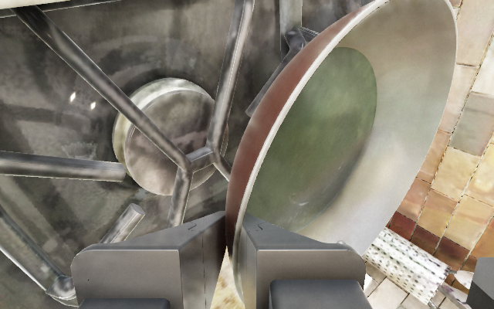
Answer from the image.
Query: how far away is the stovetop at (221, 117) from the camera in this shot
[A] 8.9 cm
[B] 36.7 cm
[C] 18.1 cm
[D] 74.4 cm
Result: [C]
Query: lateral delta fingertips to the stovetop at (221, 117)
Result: Left 1.1 cm
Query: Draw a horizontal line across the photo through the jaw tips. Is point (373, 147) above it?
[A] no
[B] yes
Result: [B]
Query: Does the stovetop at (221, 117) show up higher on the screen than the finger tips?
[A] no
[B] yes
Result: [B]
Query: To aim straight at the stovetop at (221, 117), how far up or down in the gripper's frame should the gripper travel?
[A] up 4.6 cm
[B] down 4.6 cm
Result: [A]
